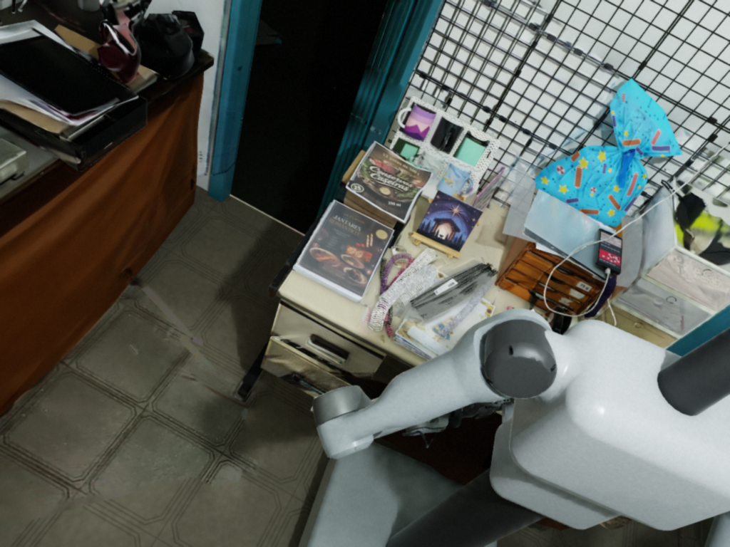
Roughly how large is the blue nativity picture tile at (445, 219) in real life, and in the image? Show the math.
Physical span ≈ 15.1 cm
Edge pixels: (427, 210), (471, 232)
Span in the image = sqrt((471 - 427)^2 + (232 - 210)^2) = 49 px
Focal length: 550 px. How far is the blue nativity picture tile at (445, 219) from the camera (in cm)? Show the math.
Depth = focal length * physical span / span in the image = 550 * 15.1 / 49 = 169.5 cm
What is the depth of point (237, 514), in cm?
180.3
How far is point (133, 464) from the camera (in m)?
1.802
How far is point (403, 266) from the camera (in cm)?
166.1
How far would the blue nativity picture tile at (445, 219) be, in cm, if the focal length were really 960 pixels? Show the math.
Depth = focal length * physical span / span in the image = 960 * 15.1 / 49 = 295.8 cm
